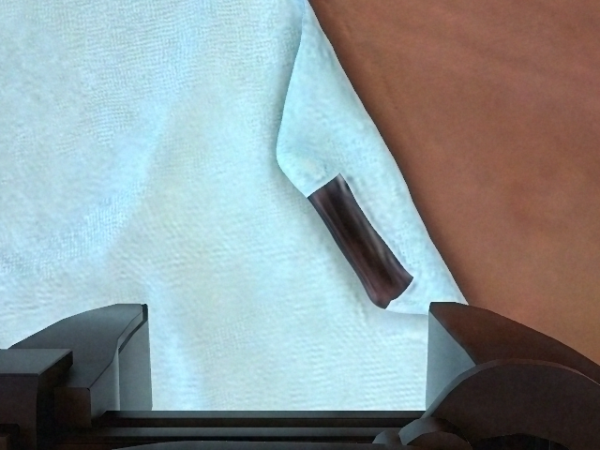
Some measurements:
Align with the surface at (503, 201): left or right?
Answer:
right
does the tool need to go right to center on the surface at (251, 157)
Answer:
no
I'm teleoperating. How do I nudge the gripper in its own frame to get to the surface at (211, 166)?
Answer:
2.9 cm to the left, then 3.9 cm up, then 10.9 cm forward
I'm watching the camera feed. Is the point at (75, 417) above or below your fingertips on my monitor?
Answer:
below
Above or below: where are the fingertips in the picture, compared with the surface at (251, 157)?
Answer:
below
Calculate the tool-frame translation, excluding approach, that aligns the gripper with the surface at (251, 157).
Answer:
1.5 cm to the left, then 4.2 cm up
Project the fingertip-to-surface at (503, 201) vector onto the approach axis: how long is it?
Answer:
11.1 cm
